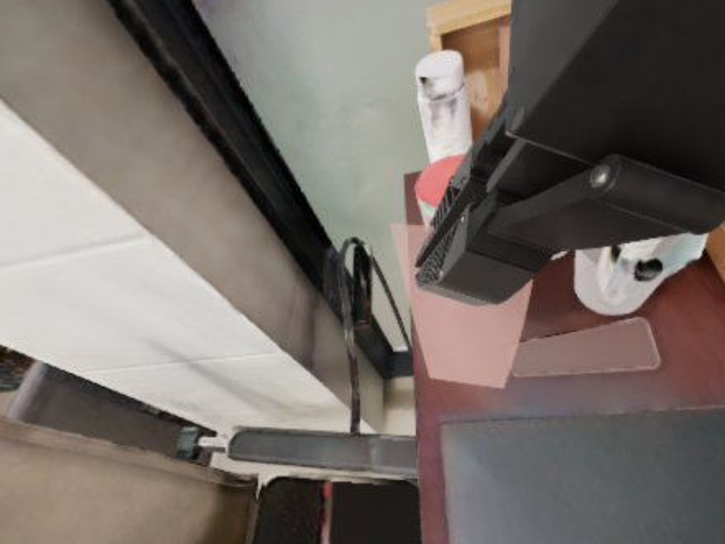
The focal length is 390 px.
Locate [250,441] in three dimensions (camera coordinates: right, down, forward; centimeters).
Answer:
(-14.9, 22.6, 50.7)

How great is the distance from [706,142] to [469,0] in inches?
14.46

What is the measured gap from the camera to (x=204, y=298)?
1.622 feet

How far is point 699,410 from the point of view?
0.996 ft

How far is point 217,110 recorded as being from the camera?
488 mm

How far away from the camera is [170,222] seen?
0.420 m

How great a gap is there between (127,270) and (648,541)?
53.9 cm

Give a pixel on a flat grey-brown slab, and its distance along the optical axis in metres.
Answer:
(622, 339), 0.343 metres

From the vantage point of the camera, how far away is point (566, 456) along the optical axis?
31.1 centimetres

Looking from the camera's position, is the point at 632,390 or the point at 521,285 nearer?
the point at 521,285

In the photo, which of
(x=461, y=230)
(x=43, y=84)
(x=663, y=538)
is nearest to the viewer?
(x=461, y=230)

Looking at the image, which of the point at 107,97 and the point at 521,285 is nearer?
the point at 521,285

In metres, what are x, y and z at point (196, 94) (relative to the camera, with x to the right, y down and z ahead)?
(-0.191, -0.202, 0.452)

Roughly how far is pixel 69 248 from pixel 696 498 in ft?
1.967

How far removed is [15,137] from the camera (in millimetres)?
303

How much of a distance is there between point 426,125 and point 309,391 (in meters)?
0.583

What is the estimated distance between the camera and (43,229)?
39.2cm

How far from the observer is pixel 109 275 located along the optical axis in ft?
1.500
